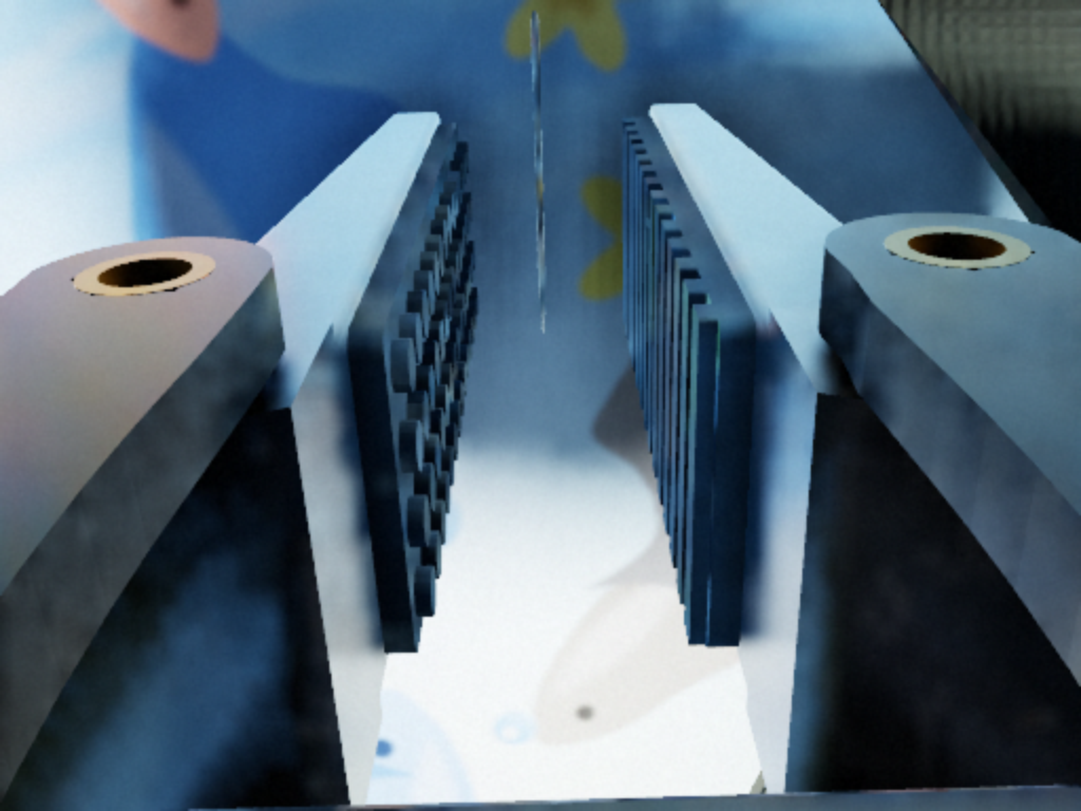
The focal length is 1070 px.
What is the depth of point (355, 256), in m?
0.067
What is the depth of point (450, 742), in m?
0.156
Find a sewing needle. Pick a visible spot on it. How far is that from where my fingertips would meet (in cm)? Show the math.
Where the fingertips would meet: at (548, 228), depth ≈ 11.3 cm
Sewing needle: at (537, 70), depth ≈ 11.4 cm
Ahead = object depth - fingertip depth = 11.4 - 11.3 = 0.1 cm
Right of the fingertips ≈ -0.1 cm
Down from the fingertips ≈ -1.7 cm
Straight-line distance = sqrt(ahead^2 + right^2 + down^2) = sqrt(0.1^2 + (-0.1)^2 + (-1.7)^2) = 1.7 cm
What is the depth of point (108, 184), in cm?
12.1
